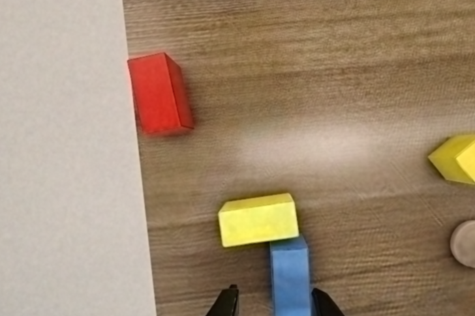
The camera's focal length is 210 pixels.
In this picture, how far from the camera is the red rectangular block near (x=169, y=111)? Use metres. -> 0.165 m.
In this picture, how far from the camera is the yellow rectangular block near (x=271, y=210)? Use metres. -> 0.168 m.
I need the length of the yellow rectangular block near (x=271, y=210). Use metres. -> 0.061 m.
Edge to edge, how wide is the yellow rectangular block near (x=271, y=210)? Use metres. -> 0.036 m.
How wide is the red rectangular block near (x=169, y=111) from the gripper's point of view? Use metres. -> 0.041 m.
